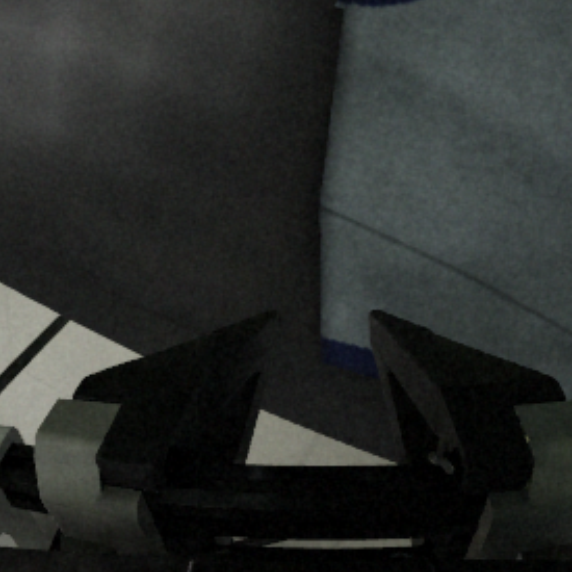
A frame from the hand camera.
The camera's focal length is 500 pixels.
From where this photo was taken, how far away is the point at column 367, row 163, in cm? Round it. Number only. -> 16
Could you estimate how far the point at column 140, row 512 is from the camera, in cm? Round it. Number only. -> 8
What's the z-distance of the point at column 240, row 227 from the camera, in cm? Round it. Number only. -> 19
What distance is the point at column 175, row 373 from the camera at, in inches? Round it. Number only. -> 4
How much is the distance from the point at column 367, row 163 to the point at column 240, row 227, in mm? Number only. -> 56
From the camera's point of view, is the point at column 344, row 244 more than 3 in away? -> yes
